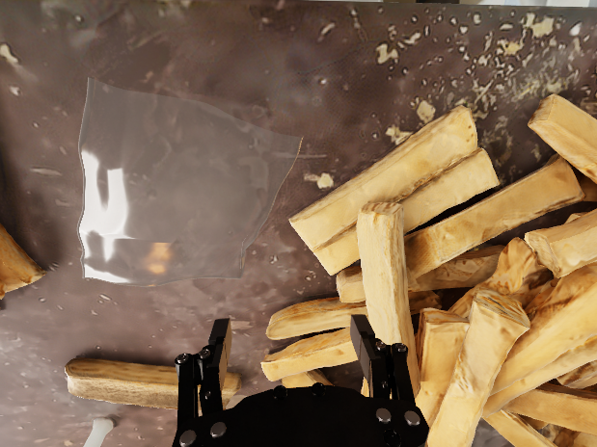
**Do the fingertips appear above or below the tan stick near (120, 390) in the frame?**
above

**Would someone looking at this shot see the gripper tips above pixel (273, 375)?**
yes

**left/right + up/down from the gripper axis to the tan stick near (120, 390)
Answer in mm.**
left: 184, down: 168

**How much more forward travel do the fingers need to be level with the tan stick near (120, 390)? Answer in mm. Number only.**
115

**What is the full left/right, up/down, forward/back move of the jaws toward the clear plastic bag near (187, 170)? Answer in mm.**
left: 72, up: 81, forward: 77

